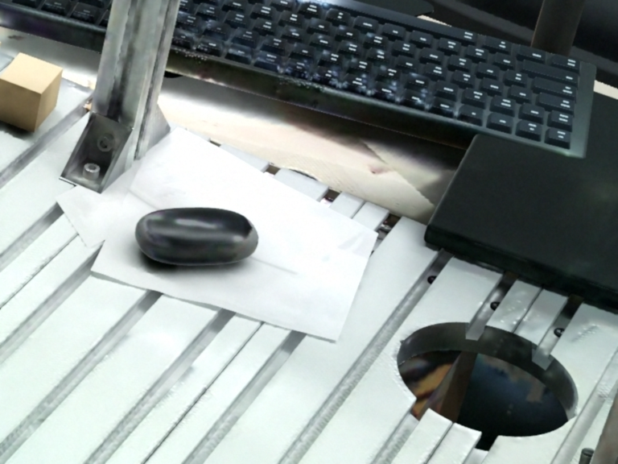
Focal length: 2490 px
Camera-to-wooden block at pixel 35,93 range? About 1.46 m
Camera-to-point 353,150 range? About 1.57 m
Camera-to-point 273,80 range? About 1.57 m
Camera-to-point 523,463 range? About 1.31 m
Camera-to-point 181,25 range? About 1.59 m
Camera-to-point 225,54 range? About 1.57 m
